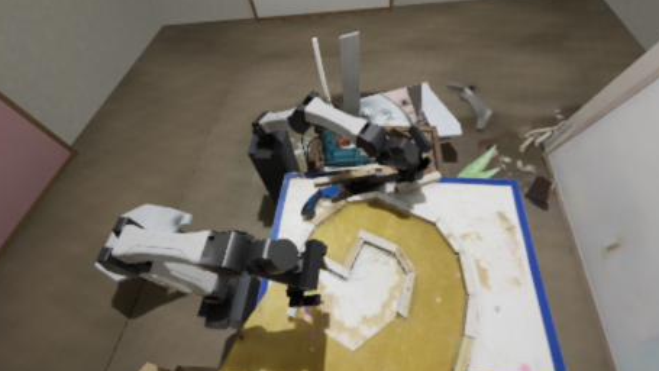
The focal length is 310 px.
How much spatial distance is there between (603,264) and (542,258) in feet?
0.769

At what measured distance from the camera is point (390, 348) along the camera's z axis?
0.835 meters

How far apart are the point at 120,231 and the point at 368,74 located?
2253 millimetres

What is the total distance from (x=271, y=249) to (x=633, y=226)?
1398 millimetres

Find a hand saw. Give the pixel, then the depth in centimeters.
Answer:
(339, 190), 108.5 centimeters

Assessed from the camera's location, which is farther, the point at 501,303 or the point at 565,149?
the point at 565,149

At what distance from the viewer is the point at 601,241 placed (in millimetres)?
1315

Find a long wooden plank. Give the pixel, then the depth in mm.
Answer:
(364, 173), 1117 mm

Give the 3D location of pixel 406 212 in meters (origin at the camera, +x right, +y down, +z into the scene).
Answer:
(0.257, 0.088, 1.025)

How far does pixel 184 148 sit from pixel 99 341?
128.7 centimetres

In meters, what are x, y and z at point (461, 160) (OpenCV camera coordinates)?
(0.819, -0.160, 1.891)

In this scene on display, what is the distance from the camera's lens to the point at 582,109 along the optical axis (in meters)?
1.509

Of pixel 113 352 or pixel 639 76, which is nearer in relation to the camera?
pixel 639 76

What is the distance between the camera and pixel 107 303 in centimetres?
169.6

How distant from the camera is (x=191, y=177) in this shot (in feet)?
6.976

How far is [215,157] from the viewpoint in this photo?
2.203 meters

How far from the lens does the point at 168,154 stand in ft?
7.499

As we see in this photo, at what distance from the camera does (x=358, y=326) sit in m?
0.879

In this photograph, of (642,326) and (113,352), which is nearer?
(642,326)
